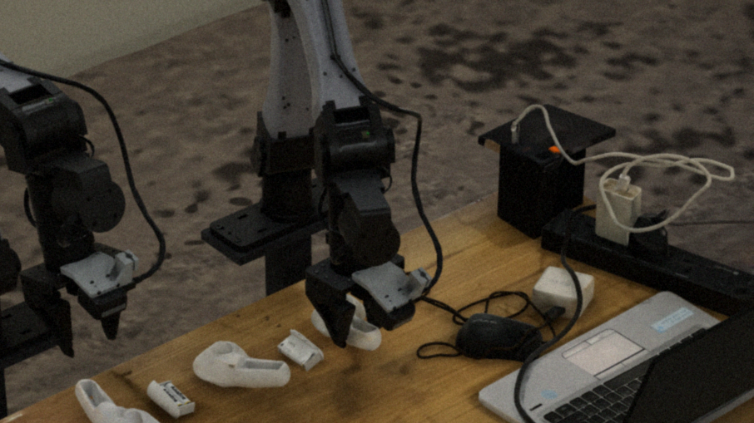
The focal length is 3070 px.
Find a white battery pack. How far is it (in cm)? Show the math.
Location: (166, 397)
Edges: (152, 381), (186, 413)
Size in the image = √((186 − 152)² + (413 − 381)²) = 47 px
Real size ≈ 5.6 cm
Depth = focal length × real size / size in the image = 3070 × 5.6 / 47 = 365.8 cm
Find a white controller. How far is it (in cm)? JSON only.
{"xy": [116, 420], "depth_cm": 342.0}
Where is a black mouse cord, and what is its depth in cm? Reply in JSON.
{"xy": [523, 309], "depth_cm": 366.1}
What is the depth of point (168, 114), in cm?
445.5
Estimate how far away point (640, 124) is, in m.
4.425
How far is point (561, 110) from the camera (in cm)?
385.5
